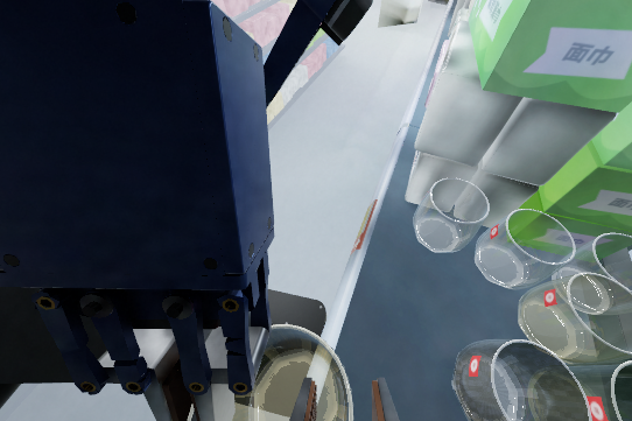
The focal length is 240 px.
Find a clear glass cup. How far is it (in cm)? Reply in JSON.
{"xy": [435, 225], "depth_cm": 31.1}
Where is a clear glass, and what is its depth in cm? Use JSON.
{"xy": [533, 251], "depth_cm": 33.8}
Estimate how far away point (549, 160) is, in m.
0.27
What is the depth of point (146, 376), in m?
0.10
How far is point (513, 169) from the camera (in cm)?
29.6
